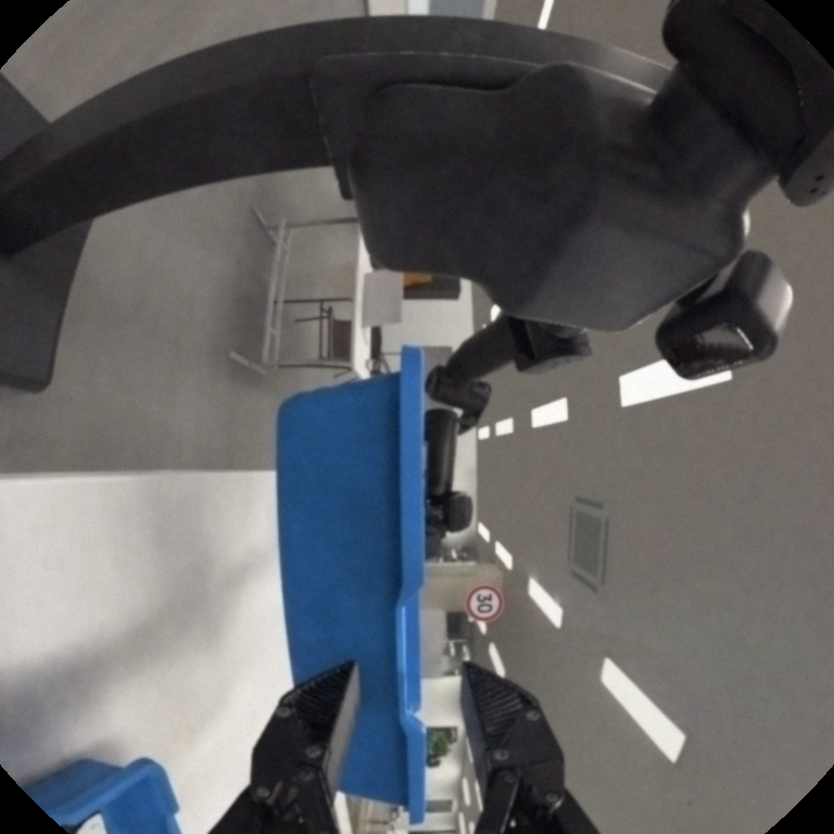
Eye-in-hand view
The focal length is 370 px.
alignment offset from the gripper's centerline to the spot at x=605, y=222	right 12.7 cm / up 25.5 cm
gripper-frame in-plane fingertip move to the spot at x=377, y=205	left 2.6 cm / up 29.1 cm
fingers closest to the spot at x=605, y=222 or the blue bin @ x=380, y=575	the blue bin @ x=380, y=575
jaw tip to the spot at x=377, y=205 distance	30.2 cm
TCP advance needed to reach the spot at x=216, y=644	28.2 cm
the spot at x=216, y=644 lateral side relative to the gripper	left
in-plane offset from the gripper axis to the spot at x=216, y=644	left 28.2 cm / down 17.5 cm
